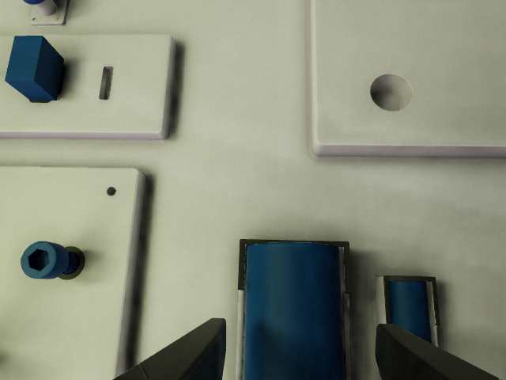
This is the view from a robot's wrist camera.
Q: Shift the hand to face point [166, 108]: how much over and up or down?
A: left 55 mm, up 71 mm
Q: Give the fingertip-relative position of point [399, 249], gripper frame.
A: right 43 mm, up 13 mm, forward 46 mm
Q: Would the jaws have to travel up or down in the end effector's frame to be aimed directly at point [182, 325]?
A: down
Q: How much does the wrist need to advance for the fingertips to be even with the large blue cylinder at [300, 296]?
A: 9 mm
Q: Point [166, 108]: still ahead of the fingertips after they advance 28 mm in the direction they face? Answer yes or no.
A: yes
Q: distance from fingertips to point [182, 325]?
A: 57 mm
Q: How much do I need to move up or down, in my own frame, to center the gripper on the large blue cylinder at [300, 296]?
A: up 9 mm
